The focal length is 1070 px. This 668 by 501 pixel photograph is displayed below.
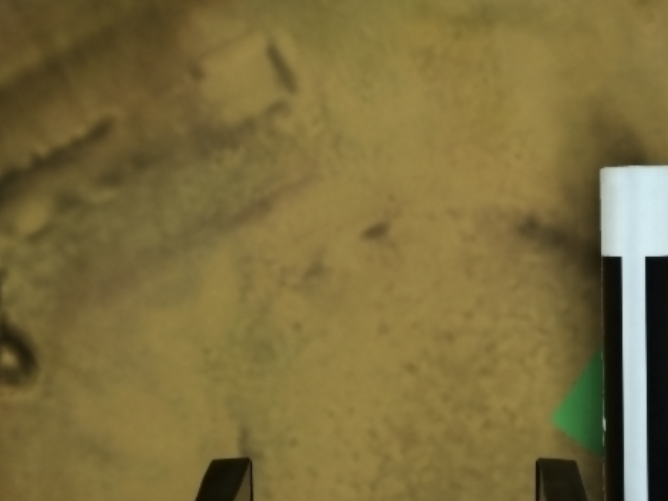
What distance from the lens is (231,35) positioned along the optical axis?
263mm

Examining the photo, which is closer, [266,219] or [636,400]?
[636,400]

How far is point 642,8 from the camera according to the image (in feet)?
0.833

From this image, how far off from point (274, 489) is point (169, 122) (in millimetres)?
94

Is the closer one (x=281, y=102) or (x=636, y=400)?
(x=636, y=400)

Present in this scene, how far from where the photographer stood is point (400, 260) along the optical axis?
0.260m

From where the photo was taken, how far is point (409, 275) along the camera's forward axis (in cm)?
26.0

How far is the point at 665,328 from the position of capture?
23.9 centimetres

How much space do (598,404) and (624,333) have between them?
25 mm

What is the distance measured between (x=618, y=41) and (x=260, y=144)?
9.1 centimetres

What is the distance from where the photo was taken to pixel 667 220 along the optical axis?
0.784ft

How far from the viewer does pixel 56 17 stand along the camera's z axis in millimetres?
266

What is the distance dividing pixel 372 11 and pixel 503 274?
71 millimetres

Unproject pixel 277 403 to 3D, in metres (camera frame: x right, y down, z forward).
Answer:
(-0.014, 0.037, 0.264)

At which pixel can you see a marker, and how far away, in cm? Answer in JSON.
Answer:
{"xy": [633, 448], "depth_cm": 24.0}

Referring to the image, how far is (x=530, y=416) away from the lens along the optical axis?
0.848ft

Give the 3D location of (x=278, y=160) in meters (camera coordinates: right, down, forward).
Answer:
(-0.013, -0.022, 0.262)
